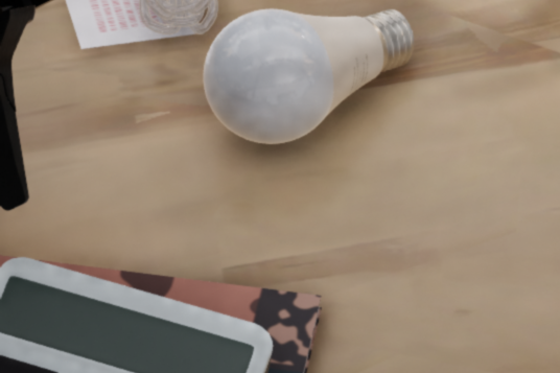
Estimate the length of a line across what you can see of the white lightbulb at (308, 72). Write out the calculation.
Actual size ≈ 5.2 cm
Opposite edges: (308, 14), (308, 132)
Apparent size = 132 − 14 = 118 px
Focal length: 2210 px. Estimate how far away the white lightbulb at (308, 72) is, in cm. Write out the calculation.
Depth = focal length × actual size ÷ apparent size = 2210 × 5.2 ÷ 118 = 97.4 cm
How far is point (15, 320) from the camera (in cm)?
86.6
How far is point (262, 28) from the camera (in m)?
0.95
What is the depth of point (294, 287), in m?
0.93
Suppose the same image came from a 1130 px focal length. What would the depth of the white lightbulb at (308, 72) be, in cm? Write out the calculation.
Depth = focal length × actual size ÷ apparent size = 1130 × 5.2 ÷ 118 = 49.8 cm
